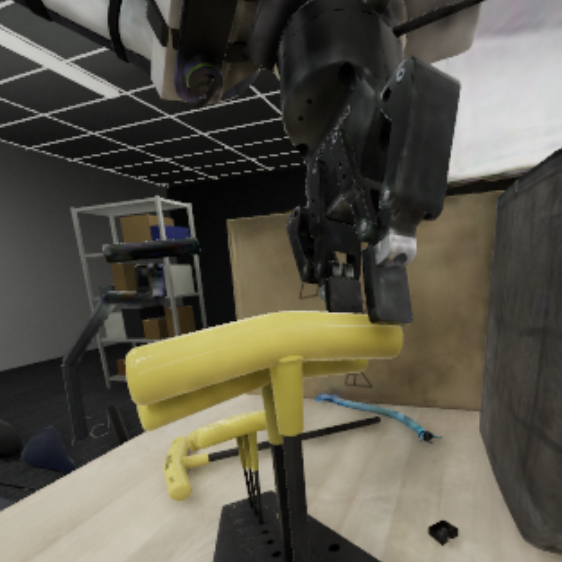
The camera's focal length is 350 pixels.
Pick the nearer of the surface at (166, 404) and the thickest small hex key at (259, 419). In the depth comparison of the surface at (166, 404) and the thickest small hex key at (259, 419), the closer one is the surface at (166, 404).
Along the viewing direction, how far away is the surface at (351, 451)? The surface at (351, 451) is at a depth of 411 millimeters.
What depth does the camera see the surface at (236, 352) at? Looking through the camera, the surface at (236, 352) is about 146 millimeters away.
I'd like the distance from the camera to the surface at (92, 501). In camera coordinates, the surface at (92, 501) has a depth of 378 millimeters.
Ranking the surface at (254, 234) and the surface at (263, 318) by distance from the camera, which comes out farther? Comparing how far the surface at (254, 234) and the surface at (263, 318) are from the camera, the farther is the surface at (254, 234).
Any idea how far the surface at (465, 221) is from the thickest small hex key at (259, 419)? A straight line from the surface at (465, 221) to the thickest small hex key at (259, 419) would be 402 millimeters long.
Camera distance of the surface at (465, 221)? In camera coordinates, the surface at (465, 221) has a depth of 483 millimeters.
